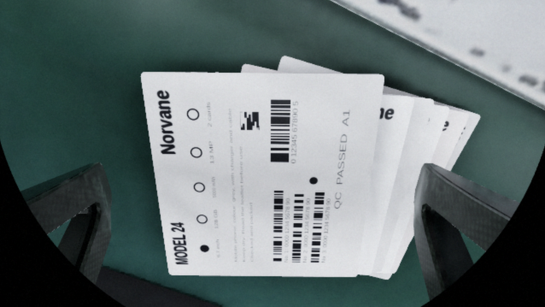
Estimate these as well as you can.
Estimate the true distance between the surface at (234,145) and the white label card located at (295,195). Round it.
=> About 1 inch, straight-line.
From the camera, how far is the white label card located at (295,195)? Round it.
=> Around 5 inches.
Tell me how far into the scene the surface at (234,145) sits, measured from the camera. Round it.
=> 5 inches.
